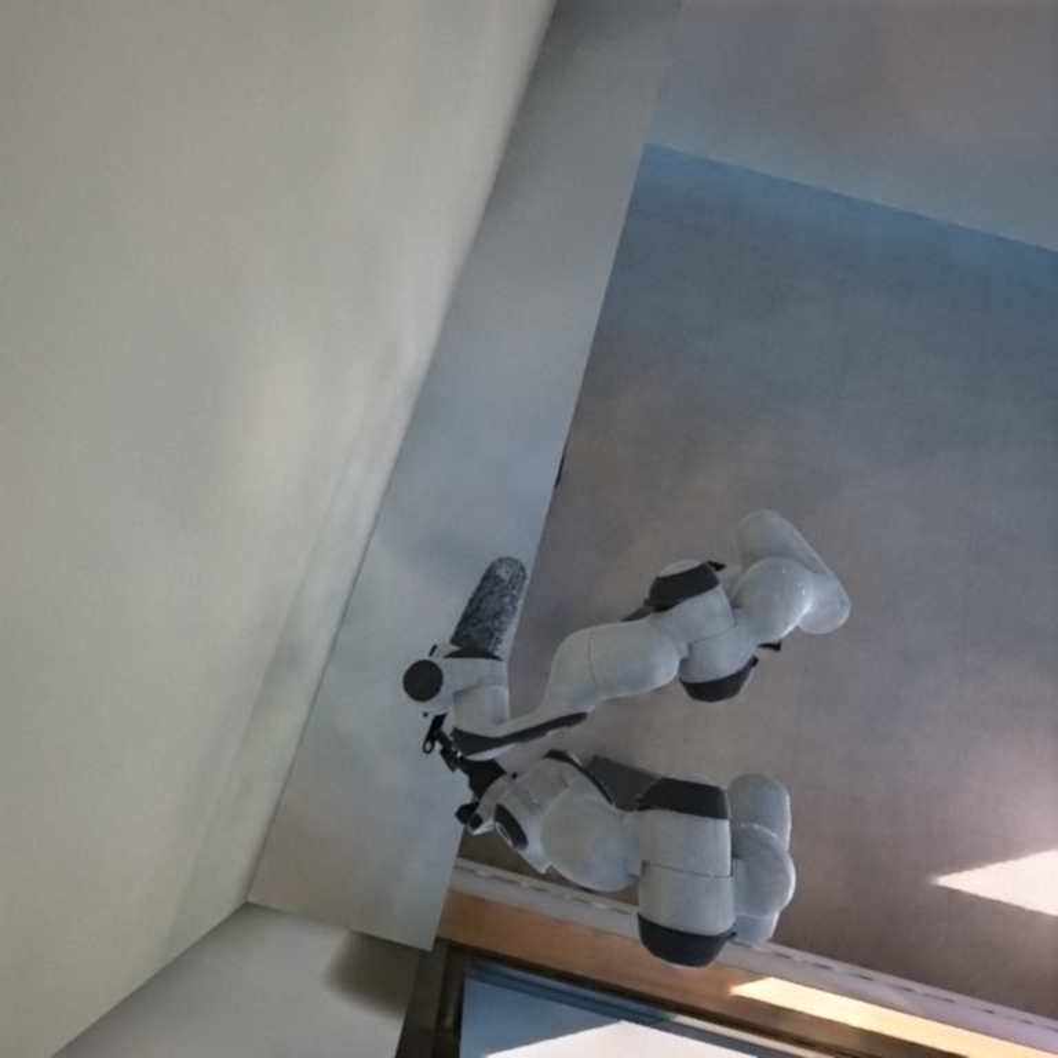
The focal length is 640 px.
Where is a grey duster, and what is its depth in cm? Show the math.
Position in the image: (499, 591)
Opposite edges: (472, 596), (515, 615)
Size in the image = √((515 - 472)² + (615 - 596)²) = 47 px
Real size ≈ 10.2 cm
Depth = focal length · real size / size in the image = 640 · 10.2 / 47 = 138.9 cm
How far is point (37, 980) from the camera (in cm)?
66.5
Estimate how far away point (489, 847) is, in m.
2.19
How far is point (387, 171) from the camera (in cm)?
102.9
